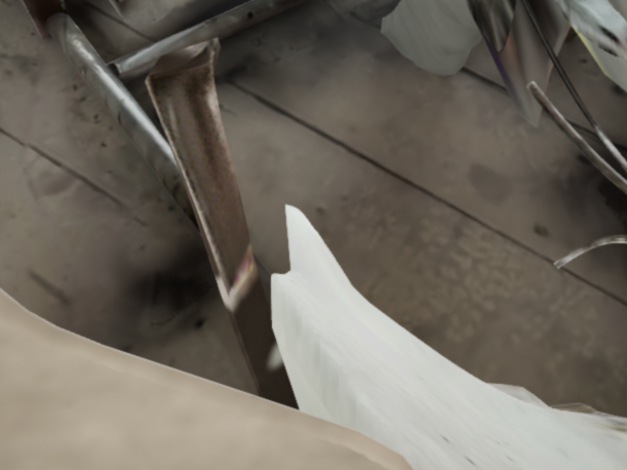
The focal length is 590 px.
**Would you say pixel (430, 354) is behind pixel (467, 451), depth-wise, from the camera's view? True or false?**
true

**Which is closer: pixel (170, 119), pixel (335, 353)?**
pixel (335, 353)

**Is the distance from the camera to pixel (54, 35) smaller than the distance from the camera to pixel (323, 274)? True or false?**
false

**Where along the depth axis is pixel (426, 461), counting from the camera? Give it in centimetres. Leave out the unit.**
23.4

